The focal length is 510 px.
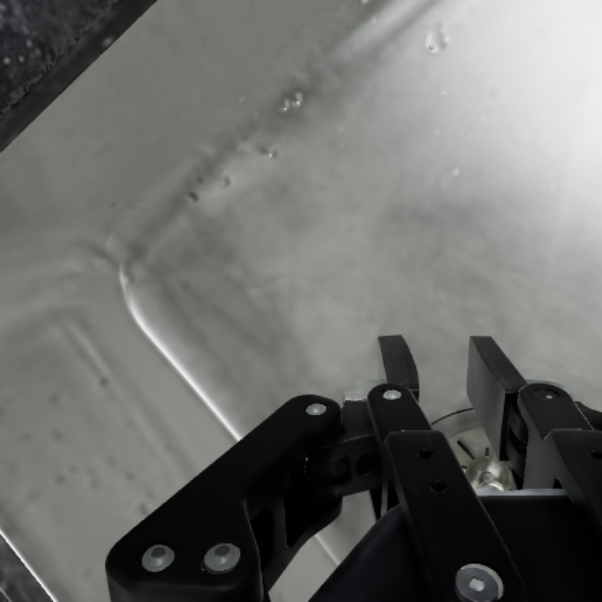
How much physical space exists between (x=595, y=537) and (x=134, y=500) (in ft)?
0.712

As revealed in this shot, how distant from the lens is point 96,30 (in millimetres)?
140

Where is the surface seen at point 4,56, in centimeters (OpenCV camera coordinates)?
(-8.4, -7.0, 14.5)

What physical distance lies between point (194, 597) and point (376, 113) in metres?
0.236

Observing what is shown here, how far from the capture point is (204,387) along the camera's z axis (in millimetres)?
318

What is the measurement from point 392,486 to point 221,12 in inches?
6.37

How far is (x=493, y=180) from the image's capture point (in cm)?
25.9

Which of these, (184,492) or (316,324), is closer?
(184,492)

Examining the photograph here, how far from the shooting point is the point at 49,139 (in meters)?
0.181

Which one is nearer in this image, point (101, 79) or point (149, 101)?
point (101, 79)

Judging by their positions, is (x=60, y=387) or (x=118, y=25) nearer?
(x=118, y=25)

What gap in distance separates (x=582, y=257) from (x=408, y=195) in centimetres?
9.6

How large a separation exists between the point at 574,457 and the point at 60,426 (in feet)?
0.719

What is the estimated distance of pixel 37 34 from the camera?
0.142 m

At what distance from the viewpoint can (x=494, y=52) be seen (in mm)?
240

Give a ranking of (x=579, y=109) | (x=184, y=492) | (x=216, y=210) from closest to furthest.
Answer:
1. (x=184, y=492)
2. (x=579, y=109)
3. (x=216, y=210)

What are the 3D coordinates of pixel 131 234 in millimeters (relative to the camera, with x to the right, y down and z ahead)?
(-96, -39, 295)

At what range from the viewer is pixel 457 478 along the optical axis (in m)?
0.088

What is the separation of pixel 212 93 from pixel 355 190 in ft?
0.296

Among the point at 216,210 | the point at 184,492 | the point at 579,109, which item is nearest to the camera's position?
the point at 184,492

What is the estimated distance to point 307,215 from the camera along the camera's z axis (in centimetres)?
28.2

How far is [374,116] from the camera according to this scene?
25.9 centimetres

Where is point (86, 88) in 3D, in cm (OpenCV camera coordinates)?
(-6.9, -6.9, 16.6)
